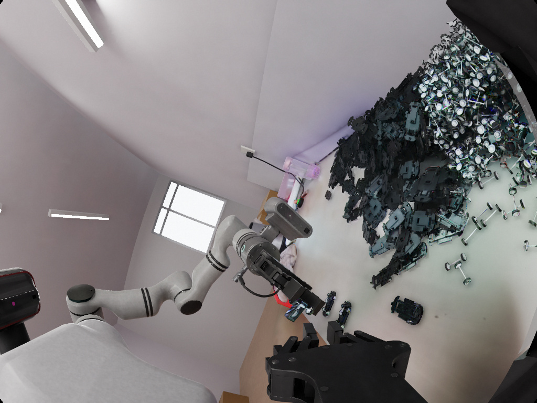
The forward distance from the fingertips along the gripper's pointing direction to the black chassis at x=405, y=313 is 8.8 cm.
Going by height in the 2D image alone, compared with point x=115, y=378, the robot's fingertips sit higher.
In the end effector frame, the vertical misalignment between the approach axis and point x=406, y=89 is 31.8 cm up.
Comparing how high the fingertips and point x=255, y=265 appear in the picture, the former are lower.
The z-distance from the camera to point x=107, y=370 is 17.5 cm.
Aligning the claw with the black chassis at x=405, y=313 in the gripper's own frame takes 14.6 cm right and 3.4 cm down.
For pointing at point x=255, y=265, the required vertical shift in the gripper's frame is up.
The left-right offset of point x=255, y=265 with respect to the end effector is 5.8 cm left.
